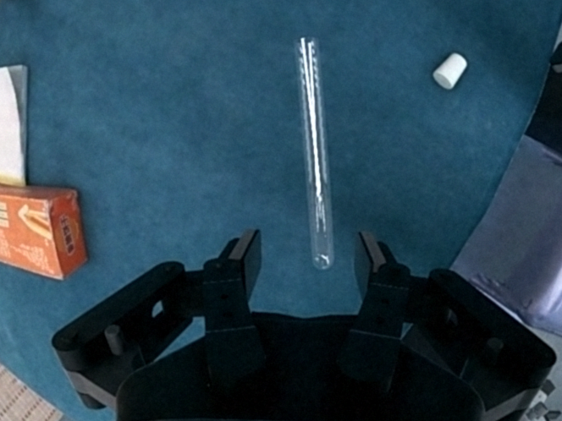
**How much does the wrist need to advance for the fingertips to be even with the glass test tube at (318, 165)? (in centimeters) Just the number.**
10.3

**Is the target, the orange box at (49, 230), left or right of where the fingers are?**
left

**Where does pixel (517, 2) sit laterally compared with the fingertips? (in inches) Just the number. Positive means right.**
8.0

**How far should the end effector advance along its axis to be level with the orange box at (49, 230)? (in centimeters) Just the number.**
7.2

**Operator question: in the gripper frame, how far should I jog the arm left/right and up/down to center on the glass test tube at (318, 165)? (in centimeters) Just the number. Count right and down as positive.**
[0.6, -2.6]

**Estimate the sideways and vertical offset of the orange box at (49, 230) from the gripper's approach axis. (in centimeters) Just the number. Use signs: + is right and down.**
[-25.3, 3.0]

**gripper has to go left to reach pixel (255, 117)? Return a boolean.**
True

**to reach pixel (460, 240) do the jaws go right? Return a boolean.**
True

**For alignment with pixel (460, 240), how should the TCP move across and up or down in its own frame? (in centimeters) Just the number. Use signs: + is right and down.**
[14.8, 4.8]

